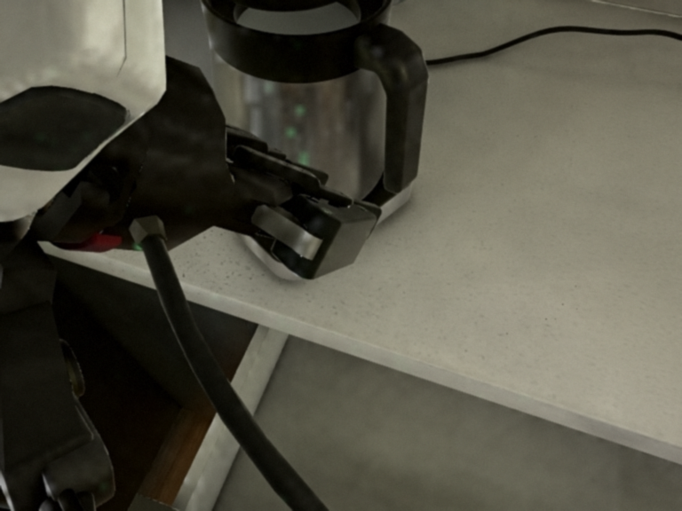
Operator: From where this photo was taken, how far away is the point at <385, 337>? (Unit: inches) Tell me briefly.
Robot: Depth: 16.1 inches.
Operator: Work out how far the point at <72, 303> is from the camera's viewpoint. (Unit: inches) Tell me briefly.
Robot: About 26.1 inches.
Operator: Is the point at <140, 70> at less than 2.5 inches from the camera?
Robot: no
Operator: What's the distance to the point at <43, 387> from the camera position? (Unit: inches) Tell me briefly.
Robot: Close to 5.4 inches.
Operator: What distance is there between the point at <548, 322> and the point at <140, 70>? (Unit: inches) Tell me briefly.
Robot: ~16.1 inches
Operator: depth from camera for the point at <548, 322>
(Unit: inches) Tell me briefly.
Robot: About 16.5 inches.
